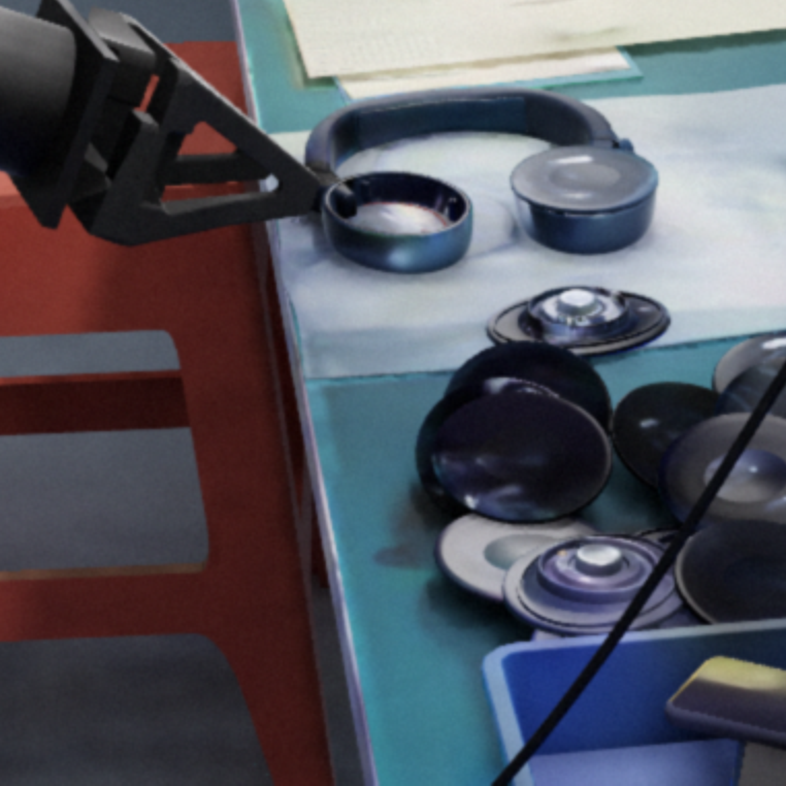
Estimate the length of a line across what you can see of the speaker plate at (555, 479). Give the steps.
Actual size ≈ 7.0 cm
Edge pixels: (433, 459), (612, 459)
Apparent size = 612 - 433 = 179 px
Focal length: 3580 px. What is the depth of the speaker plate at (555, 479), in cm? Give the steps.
Distance = focal length · actual size / apparent size = 3580 · 7.0 / 179 = 140.0 cm
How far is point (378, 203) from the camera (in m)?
1.684
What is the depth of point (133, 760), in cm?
256.8
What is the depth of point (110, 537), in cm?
289.0
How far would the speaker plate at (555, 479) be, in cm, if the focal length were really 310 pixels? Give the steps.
Distance = focal length · actual size / apparent size = 310 · 7.0 / 179 = 12.1 cm
